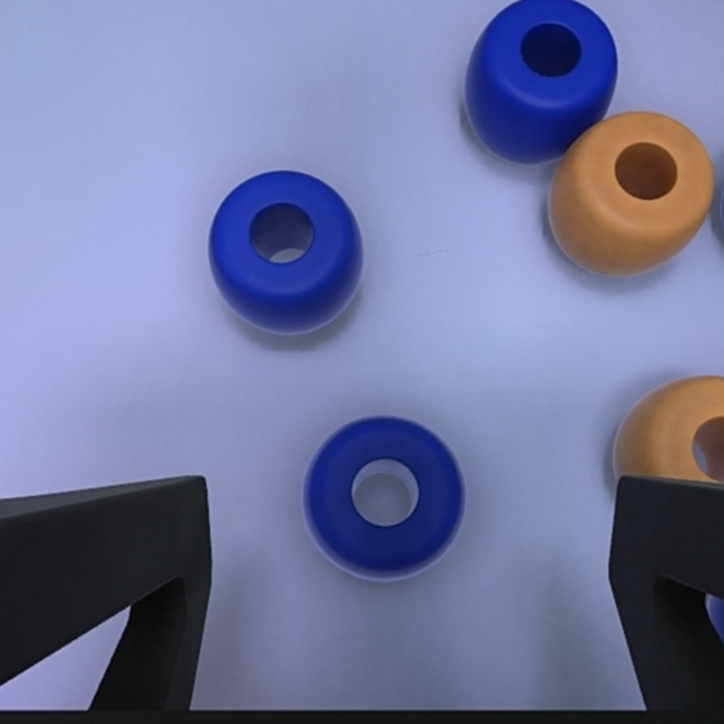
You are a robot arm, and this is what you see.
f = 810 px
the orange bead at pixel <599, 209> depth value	5.6 inches.
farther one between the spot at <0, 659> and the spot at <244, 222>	The spot at <244, 222>.
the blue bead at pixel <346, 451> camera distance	5.2 inches.
